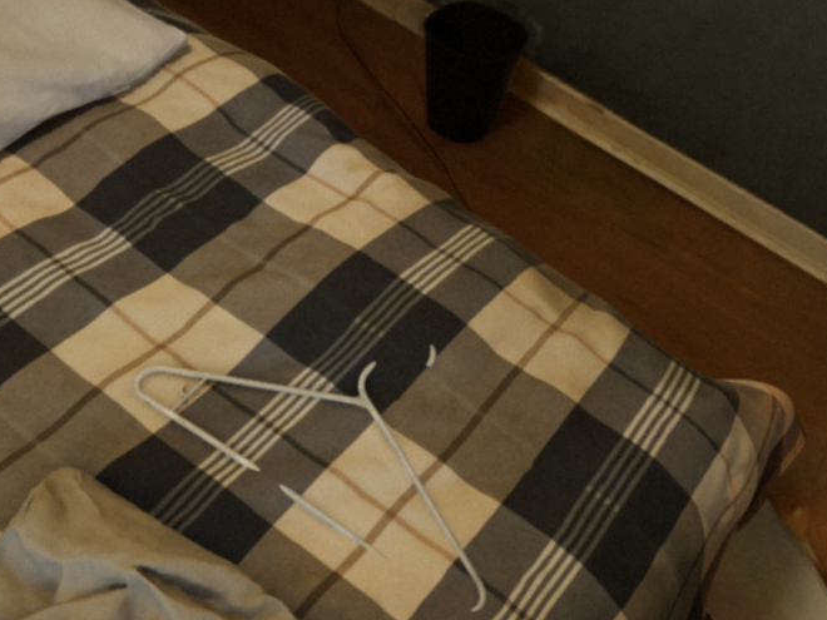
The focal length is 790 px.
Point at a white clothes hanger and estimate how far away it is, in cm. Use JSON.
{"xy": [392, 441], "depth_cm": 81.8}
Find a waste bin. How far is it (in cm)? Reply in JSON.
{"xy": [462, 58], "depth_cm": 187.0}
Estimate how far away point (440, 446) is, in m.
0.831
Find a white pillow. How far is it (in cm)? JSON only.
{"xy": [1, 40], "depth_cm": 97.9}
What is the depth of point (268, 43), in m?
2.248
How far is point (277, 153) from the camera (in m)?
1.057
